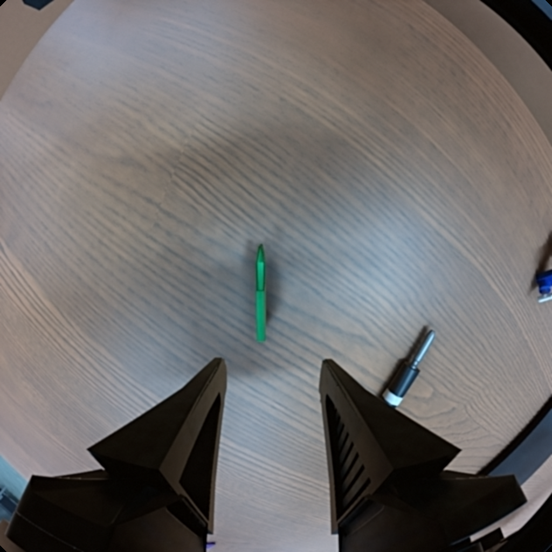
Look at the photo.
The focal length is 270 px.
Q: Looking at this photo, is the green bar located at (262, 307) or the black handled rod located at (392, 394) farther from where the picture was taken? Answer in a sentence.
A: The black handled rod is more distant.
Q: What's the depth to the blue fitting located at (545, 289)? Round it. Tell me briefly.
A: About 0.14 m from the camera.
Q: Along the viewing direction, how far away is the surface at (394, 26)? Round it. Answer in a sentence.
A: That's 0.12 m.
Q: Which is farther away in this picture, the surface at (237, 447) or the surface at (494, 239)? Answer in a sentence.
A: I'd go with the surface at (237, 447).
